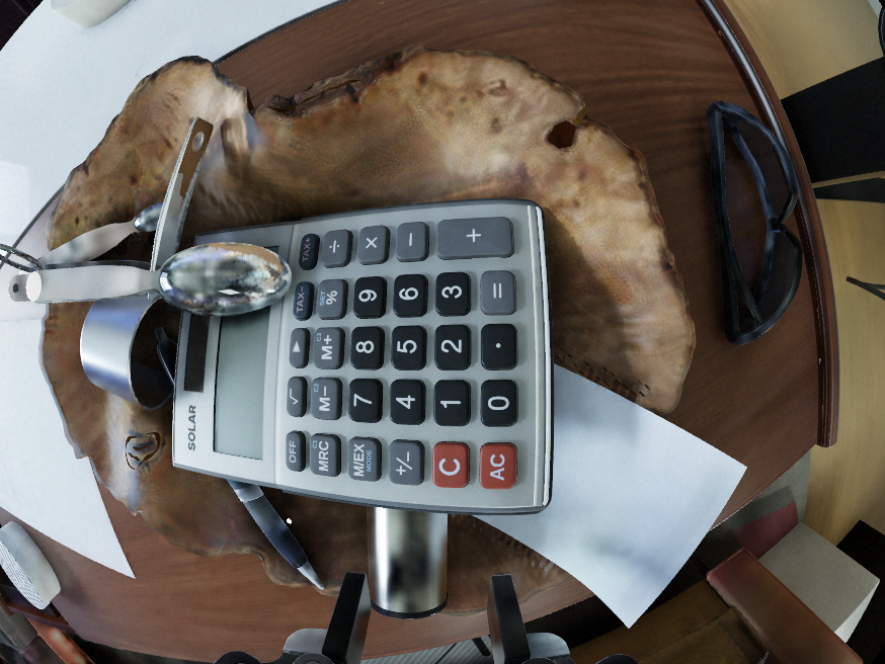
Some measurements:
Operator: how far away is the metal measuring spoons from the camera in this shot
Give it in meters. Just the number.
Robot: 0.113
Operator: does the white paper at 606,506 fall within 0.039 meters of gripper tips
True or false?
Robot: False
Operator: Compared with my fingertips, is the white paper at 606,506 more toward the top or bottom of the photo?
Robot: Top
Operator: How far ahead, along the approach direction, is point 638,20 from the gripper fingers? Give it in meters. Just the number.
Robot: 0.075
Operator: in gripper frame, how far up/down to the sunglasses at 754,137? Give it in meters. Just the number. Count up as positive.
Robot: 0.197
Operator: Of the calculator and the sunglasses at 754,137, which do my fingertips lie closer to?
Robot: calculator
